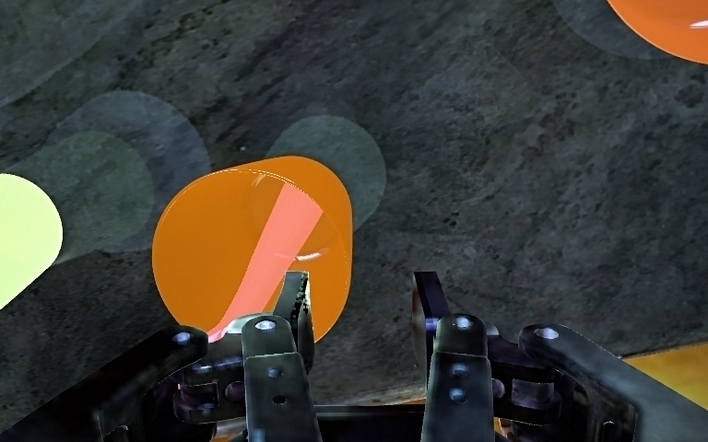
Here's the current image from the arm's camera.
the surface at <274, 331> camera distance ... 14.6 centimetres
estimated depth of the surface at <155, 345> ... 13.9 centimetres
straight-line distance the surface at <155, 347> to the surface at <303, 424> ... 4.9 centimetres
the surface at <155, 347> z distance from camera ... 13.8 centimetres
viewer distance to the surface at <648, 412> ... 11.3 centimetres
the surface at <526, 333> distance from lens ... 14.3 centimetres
